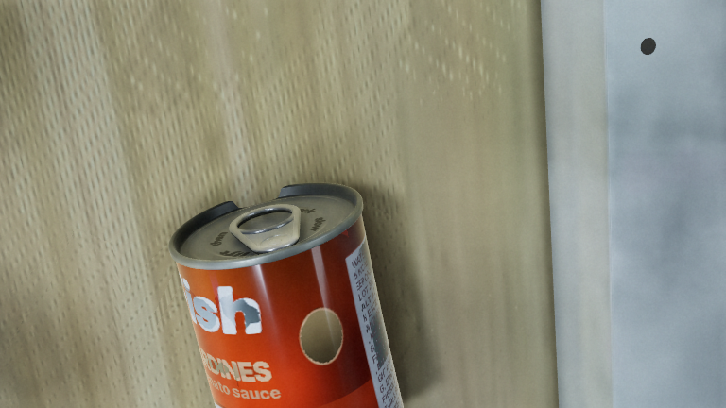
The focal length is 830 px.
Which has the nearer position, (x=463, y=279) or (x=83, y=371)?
(x=83, y=371)

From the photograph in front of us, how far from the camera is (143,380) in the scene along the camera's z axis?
25.4 centimetres

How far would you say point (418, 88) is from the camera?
0.820 ft

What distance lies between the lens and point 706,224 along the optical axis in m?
0.242

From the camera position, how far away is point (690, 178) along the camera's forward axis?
236mm

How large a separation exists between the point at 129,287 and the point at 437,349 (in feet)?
0.334

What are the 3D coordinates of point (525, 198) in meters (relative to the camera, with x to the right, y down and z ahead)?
(0.053, -0.002, 0.269)

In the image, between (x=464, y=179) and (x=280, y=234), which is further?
(x=464, y=179)

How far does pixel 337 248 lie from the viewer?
8.25 inches

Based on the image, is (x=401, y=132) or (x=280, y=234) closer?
(x=280, y=234)

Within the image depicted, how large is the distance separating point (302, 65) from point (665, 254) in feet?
0.390

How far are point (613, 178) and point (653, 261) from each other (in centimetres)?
3.0

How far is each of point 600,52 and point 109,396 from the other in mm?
175

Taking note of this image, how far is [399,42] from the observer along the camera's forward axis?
24.5cm

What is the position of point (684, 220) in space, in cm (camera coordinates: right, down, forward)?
(9.3, 0.5, 23.9)

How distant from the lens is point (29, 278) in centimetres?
23.7

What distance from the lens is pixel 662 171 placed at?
0.765ft
